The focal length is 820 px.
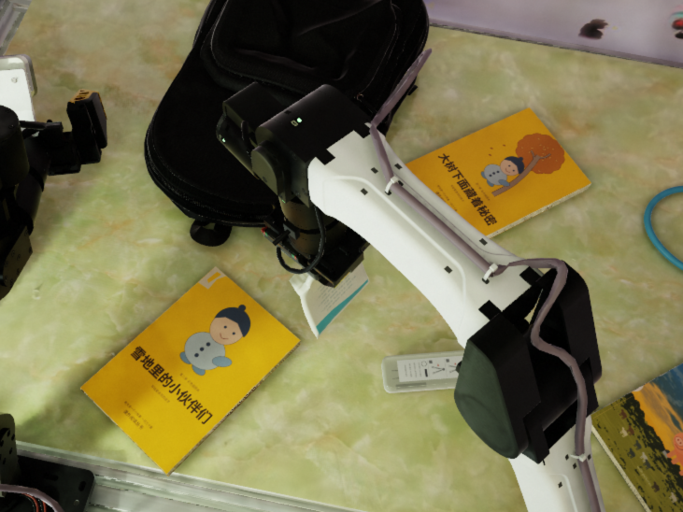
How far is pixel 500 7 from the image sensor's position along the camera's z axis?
1.193 m

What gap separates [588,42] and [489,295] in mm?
812

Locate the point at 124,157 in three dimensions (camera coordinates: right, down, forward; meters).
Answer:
(-0.286, -0.130, 1.083)

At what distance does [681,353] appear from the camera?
98.6cm

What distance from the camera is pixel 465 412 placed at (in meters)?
0.601

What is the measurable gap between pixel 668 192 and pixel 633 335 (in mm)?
218

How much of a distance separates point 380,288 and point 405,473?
22.7 centimetres

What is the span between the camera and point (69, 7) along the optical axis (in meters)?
1.200

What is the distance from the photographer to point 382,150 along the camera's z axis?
584mm

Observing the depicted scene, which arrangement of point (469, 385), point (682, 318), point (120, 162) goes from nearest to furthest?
point (469, 385) < point (682, 318) < point (120, 162)

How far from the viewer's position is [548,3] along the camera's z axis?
3.837 feet

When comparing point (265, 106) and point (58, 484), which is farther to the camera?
point (58, 484)

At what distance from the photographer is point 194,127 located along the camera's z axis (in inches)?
40.65

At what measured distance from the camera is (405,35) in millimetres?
1090

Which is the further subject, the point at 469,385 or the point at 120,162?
the point at 120,162

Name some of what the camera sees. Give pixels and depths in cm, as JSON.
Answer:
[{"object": "long translucent case", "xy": [418, 372], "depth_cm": 94.2}, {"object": "yellow book", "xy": [220, 335], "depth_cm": 95.8}]

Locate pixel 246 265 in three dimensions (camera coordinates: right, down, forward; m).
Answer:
(-0.118, 0.012, 1.017)

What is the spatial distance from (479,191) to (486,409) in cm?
53.9
